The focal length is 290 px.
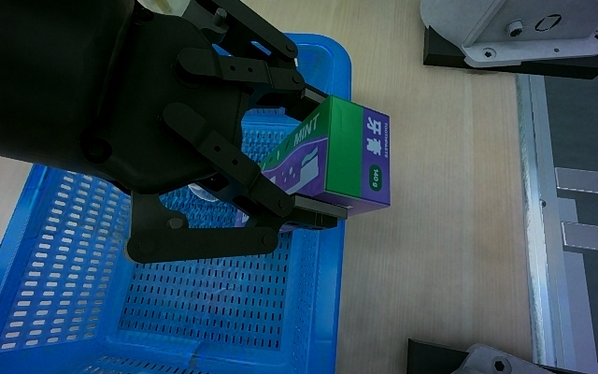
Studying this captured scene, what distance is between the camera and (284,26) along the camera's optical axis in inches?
16.73

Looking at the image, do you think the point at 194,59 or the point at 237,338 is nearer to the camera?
the point at 194,59

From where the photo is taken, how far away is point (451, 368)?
0.842 feet

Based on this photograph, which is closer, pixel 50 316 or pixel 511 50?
pixel 50 316

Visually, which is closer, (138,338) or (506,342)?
(506,342)

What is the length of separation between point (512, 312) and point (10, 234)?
1.494 ft

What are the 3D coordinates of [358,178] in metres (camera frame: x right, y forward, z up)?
(0.030, 0.148, 0.005)

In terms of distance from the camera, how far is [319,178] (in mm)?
145

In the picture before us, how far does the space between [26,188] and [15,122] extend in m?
0.22

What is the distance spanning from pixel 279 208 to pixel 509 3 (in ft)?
1.16

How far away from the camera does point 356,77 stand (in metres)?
0.39

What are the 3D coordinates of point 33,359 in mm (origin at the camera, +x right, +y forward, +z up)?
(-222, 243, -144)

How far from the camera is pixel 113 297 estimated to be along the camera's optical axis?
31.2 centimetres

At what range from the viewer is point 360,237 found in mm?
321

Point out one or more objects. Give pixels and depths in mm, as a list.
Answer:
- blue basket (148, 344): 297 mm

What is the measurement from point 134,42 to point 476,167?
351 mm

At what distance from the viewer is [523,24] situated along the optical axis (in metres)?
0.33

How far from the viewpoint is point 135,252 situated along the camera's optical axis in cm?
10.0
